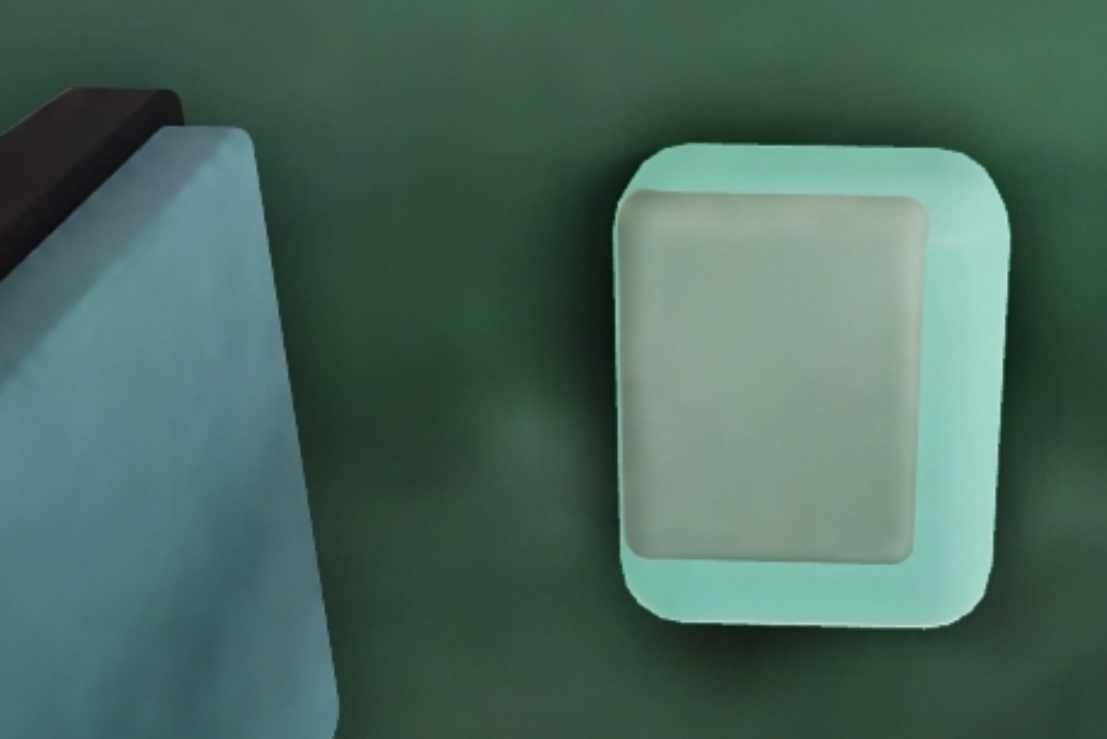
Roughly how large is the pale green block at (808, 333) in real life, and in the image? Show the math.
Real span ~ 2.5 cm
Endpoints: (802, 624), (813, 145)
Span in pixels = sqrt((813 - 802)**2 + (624 - 145)**2) = 479 px
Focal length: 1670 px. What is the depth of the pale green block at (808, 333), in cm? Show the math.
Distance from the camera = focal length * real span / span in pixels = 1670 * 2.5 / 479 = 8.7 cm
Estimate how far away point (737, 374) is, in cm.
8.2
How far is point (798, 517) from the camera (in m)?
0.09
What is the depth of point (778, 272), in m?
0.08
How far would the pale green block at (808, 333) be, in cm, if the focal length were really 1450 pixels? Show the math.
Distance from the camera = focal length * real span / span in pixels = 1450 * 2.5 / 479 = 7.6 cm
